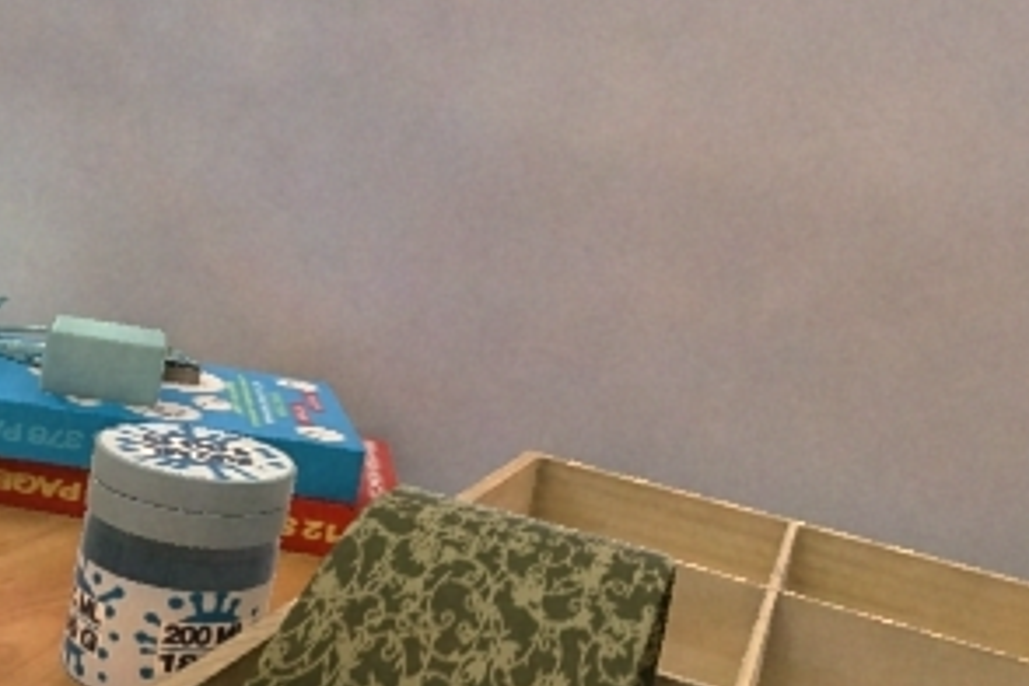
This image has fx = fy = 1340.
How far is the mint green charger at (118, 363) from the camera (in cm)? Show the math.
Real span: about 6.3 cm
Edges: (46, 353), (199, 375)
Span in pixels = sqrt((199 - 46)^2 + (375 - 353)^2) = 155 px
Depth = focal length * real span / span in pixels = 1340 * 6.3 / 155 = 54.5 cm
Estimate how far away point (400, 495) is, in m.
0.311
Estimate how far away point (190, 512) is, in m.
0.374
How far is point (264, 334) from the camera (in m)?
0.716
